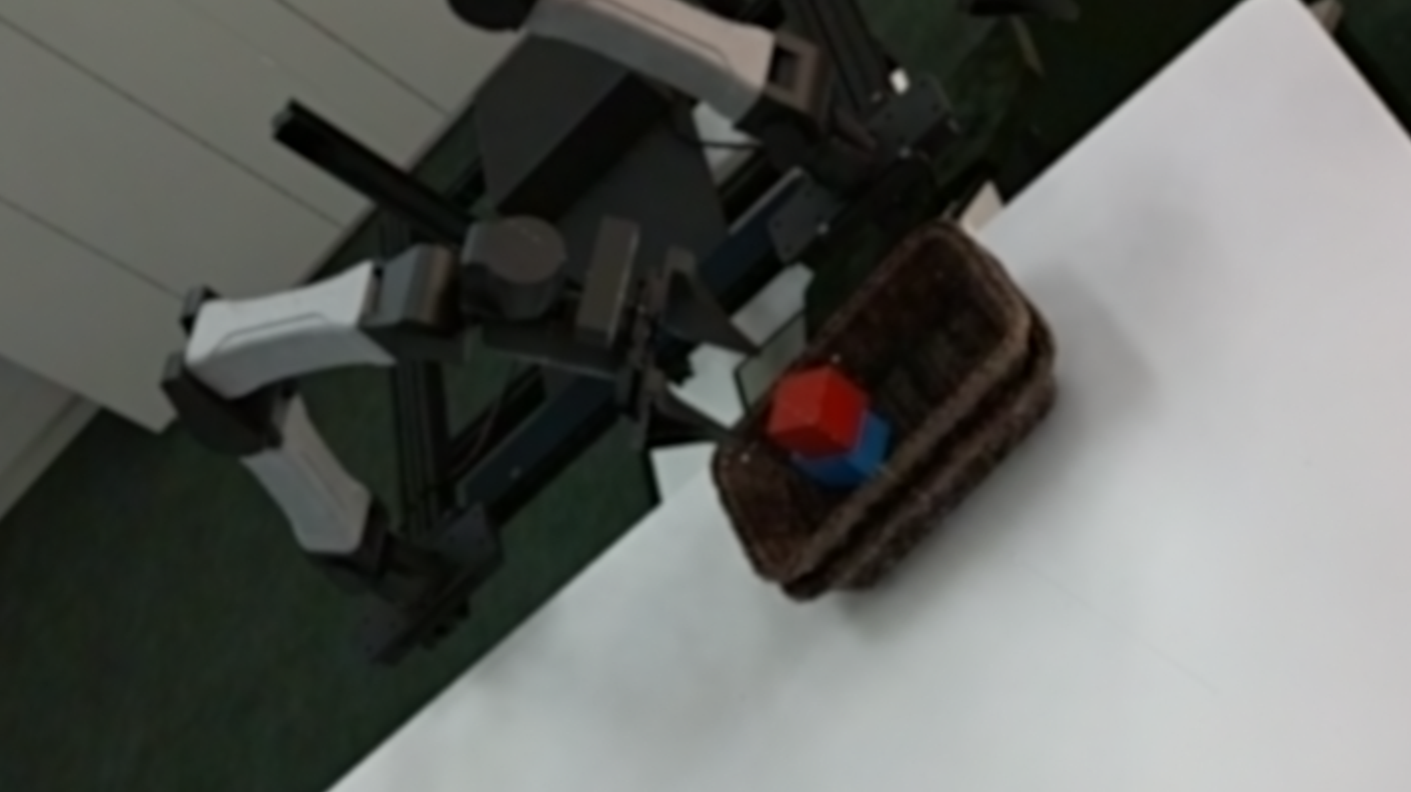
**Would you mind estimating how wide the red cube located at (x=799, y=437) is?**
Approximately 0.07 m.

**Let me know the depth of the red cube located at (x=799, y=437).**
Approximately 1.40 m.

